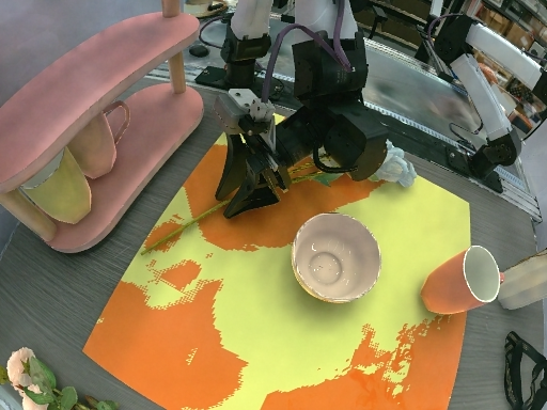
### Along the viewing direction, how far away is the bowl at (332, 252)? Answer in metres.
0.365 meters

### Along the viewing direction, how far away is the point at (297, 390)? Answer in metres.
0.273 meters

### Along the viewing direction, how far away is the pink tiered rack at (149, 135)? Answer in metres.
0.412 meters

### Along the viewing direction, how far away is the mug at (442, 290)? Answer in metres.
0.291 meters

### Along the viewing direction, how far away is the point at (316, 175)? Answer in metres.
0.406 meters

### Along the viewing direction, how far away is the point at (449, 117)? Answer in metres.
0.626 meters

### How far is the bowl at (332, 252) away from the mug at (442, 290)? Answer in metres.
0.168 meters

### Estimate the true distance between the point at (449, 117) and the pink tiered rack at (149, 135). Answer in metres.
0.772 meters

